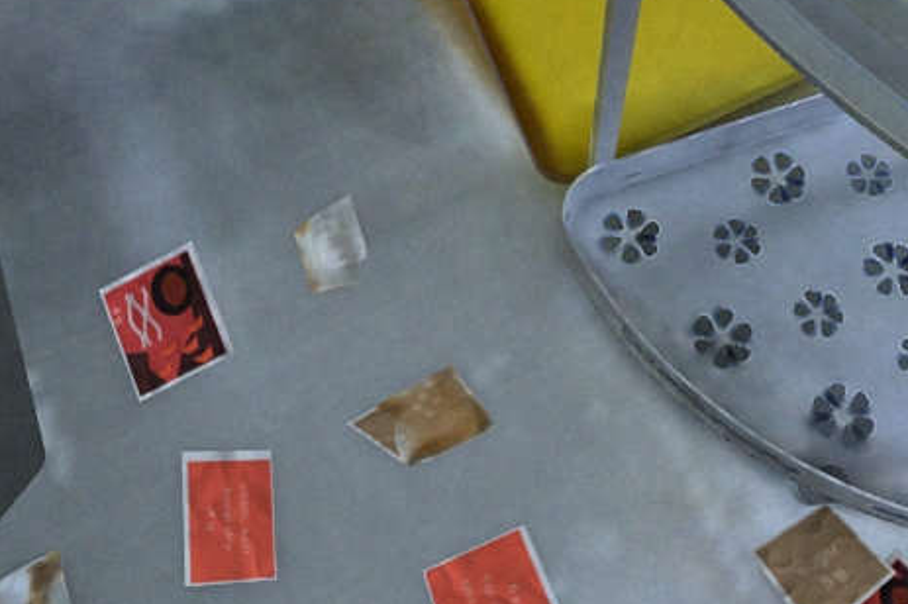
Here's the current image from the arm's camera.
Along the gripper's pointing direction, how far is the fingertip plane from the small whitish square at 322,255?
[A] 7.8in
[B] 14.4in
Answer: [B] 14.4in
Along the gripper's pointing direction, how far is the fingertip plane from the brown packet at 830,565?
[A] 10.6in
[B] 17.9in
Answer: [A] 10.6in
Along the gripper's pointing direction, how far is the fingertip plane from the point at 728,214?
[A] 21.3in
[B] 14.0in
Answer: [B] 14.0in
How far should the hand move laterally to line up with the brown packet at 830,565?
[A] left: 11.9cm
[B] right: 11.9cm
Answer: [B] right: 11.9cm
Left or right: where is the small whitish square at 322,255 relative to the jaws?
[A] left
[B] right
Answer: [A] left
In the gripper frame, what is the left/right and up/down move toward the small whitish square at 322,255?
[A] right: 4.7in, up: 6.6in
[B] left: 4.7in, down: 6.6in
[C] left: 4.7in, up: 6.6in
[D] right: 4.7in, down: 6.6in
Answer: [B] left: 4.7in, down: 6.6in
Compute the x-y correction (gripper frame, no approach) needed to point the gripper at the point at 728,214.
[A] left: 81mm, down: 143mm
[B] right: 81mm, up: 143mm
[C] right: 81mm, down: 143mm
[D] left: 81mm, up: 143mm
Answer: [C] right: 81mm, down: 143mm
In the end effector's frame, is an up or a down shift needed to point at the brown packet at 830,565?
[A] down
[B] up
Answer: [A] down
